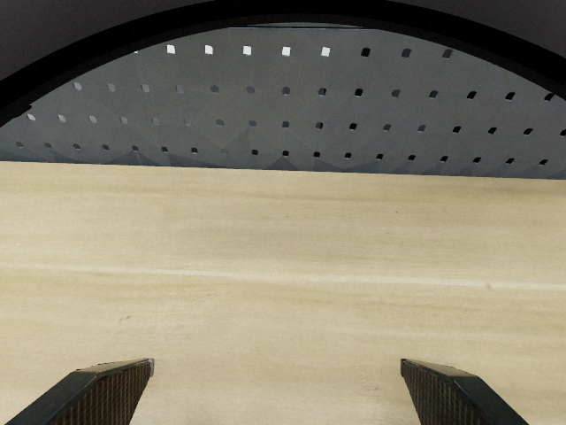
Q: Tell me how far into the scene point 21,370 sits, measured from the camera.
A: From where the picture was taken, point 21,370 is about 13.1 cm away.
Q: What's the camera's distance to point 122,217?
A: The camera sees point 122,217 at a depth of 20.3 cm.
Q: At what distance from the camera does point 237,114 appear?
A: The distance from the camera to point 237,114 is 22.0 cm.
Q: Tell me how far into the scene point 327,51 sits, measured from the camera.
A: The camera is separated from point 327,51 by 47.0 cm.
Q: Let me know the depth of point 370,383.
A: Relative to the camera, point 370,383 sits at a depth of 12.7 cm.
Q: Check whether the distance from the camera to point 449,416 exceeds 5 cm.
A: yes
